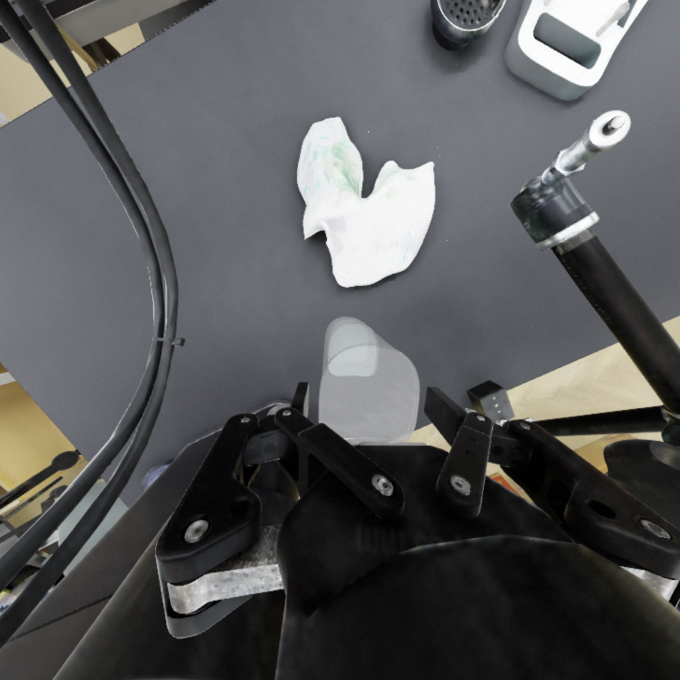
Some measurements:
Q: Who's farther from the camera here, the spot at pixel [165, 179] or the spot at pixel [49, 613]?
A: The spot at pixel [165, 179].
Q: Where along the depth axis is the white board at [605, 18], counting from the camera?
A: 0.267 m.
Q: What's the camera depth reading for the spot at pixel [39, 273]?
A: 0.317 m.
